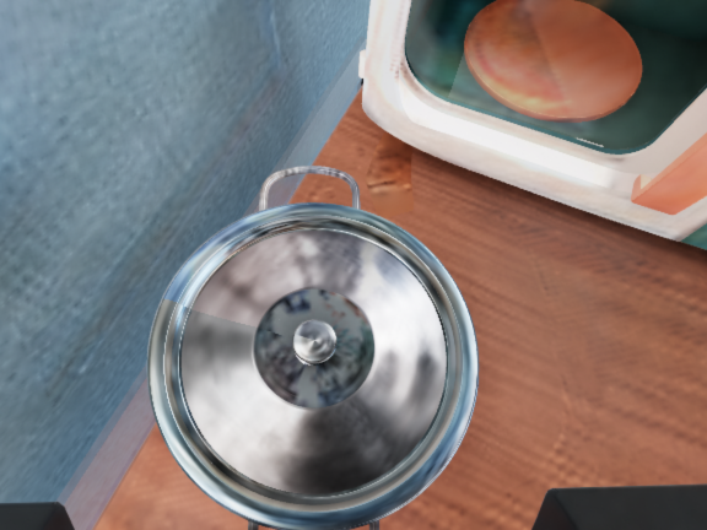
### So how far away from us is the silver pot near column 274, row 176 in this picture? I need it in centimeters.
17.0 centimeters

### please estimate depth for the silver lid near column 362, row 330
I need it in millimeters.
144 millimeters

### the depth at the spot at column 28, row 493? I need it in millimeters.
256 millimeters

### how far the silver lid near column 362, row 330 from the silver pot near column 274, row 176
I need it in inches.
2.6 inches

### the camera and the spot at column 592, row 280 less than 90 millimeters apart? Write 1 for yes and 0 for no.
0

